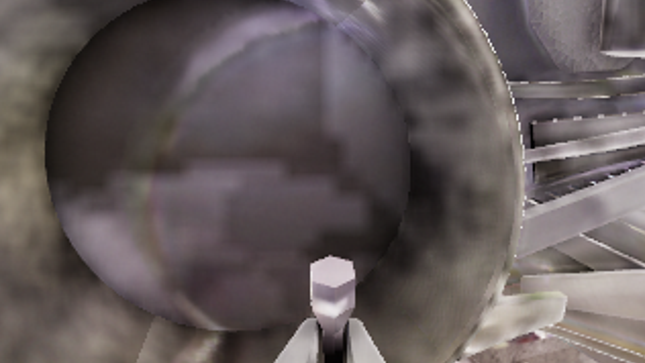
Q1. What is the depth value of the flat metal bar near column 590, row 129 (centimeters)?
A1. It's roughly 31.3 centimeters from the lens.

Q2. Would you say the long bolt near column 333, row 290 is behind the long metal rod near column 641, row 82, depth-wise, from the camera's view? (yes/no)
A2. no

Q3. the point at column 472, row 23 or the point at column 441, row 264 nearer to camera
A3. The closer one is the point at column 472, row 23.

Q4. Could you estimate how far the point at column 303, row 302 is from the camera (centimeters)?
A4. It's 22.4 centimeters away.

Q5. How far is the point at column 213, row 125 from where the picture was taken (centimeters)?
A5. About 18.9 centimeters from the camera.

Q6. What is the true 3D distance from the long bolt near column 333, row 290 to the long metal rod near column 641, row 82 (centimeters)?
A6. Roughly 33.2 centimeters.

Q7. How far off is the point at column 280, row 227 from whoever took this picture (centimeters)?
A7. The point at column 280, row 227 sits about 21.0 centimeters away.

